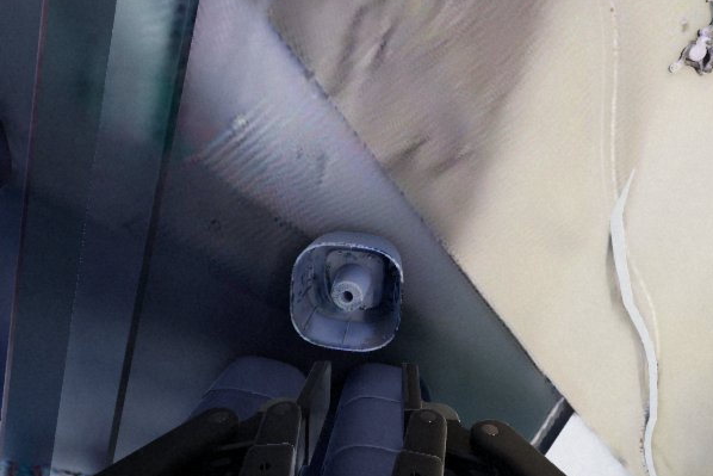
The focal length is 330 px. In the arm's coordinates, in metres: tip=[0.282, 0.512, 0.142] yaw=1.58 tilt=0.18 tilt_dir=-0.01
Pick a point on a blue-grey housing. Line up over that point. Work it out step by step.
Blue-grey housing: pixel (326, 280)
Where the gripper would land: (380, 283)
Gap right in the image ≈ -0.046 m
Gap up in the image ≈ 0.000 m
Image right, in the arm's axes = (cos(yaw), sin(yaw)) = (cos(1.58), sin(1.58)) = (-0.009, 1.000)
Image up, in the arm's axes = (-sin(yaw), cos(yaw)) = (-1.000, -0.009)
Move = gap right · image right + gap up · image up = -0.046 · (-0.009, 1.000) + 0.000 · (-1.000, -0.009) = (0.000, -0.046) m
Goal = tip + move = (0.282, 0.512) + (0.000, -0.046) = (0.282, 0.466) m
Length of the move = √(0.000² + (-0.046)²) = 0.046 m
Already lined up (within 0.02 m)? 0.046 ≥ 0.02, so no
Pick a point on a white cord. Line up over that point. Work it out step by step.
White cord: pixel (626, 300)
Where the gripper would land: (380, 283)
Gap right in the image ≈ 0.190 m
Gap up in the image ≈ -0.002 m
Image right, in the arm's axes = (cos(yaw), sin(yaw)) = (cos(1.58), sin(1.58)) = (-0.009, 1.000)
Image up, in the arm's axes = (-sin(yaw), cos(yaw)) = (-1.000, -0.009)
Move = gap right · image right + gap up · image up = 0.190 · (-0.009, 1.000) + (-0.002) · (-1.000, -0.009) = (0.000, 0.190) m
Goal = tip + move = (0.282, 0.512) + (0.000, 0.190) = (0.282, 0.702) m
Length of the move = √(0.000² + 0.190²) = 0.190 m
Already lined up (within 0.02 m)? 0.190 ≥ 0.02, so no
